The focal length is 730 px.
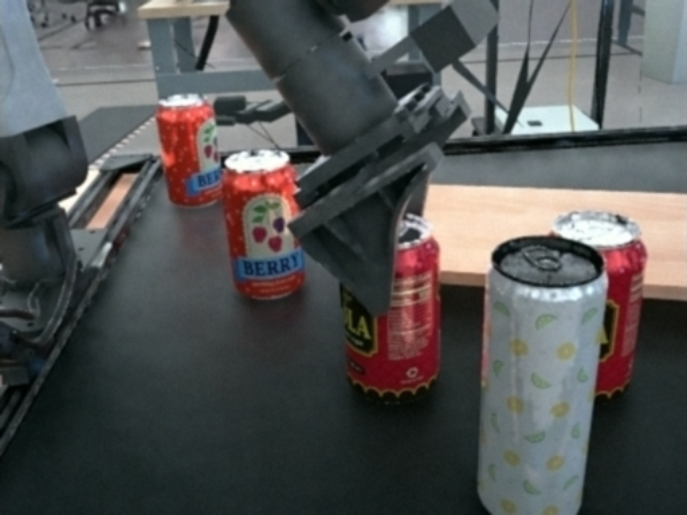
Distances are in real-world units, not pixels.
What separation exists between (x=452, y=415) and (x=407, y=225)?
132 mm

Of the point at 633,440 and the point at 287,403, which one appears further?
the point at 287,403

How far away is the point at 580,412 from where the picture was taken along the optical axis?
36.6 cm

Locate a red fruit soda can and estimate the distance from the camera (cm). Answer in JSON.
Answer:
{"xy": [199, 162], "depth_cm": 83.2}

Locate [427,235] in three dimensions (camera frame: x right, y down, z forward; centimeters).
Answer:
(5.3, -1.4, 46.4)

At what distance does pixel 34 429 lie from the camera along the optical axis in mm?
504

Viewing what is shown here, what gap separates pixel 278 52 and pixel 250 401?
244mm

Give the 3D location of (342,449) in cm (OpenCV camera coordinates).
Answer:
(0.0, 12.4, 47.0)

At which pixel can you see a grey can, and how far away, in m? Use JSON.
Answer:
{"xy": [549, 342], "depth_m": 0.343}

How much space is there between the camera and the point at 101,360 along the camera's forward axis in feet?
1.90

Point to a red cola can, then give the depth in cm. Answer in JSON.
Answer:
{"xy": [401, 361], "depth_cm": 48.3}

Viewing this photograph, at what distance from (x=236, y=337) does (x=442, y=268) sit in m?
0.18

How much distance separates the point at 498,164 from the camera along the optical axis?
3.113 feet

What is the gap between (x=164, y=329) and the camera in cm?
61.7

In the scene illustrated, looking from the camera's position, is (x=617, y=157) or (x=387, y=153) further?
(x=617, y=157)

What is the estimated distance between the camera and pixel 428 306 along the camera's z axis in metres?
0.48

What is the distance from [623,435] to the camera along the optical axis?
469mm

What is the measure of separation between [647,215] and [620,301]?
256 millimetres

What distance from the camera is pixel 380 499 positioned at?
0.43 metres

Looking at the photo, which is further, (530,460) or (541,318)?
(530,460)
